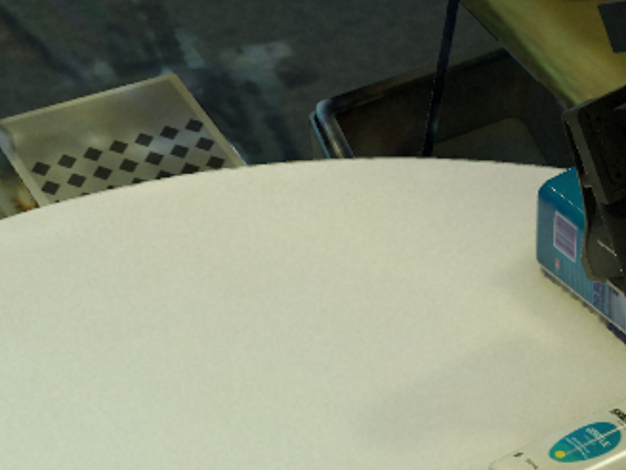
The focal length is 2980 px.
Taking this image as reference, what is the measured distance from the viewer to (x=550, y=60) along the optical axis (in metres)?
2.386

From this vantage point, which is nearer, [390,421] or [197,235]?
[390,421]

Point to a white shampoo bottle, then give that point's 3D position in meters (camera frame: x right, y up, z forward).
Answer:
(609,453), at (0.148, -0.109, 1.479)

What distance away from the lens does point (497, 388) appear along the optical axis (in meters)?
1.560

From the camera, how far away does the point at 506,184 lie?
5.563 feet

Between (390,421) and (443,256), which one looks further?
(443,256)

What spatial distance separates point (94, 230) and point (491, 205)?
224mm

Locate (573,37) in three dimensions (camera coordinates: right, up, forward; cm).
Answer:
(21.2, 16.1, 242.9)

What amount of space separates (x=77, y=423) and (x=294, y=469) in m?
0.119

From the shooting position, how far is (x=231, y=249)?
1.657 meters

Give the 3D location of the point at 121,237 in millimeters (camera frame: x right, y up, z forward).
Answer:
(-107, -2, 1667)

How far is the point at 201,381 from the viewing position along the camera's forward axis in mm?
1572

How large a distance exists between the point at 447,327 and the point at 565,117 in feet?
0.572

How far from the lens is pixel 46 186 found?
3383mm

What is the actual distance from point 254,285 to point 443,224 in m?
0.116

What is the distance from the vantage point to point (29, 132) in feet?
11.353

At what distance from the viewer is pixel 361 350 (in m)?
1.587
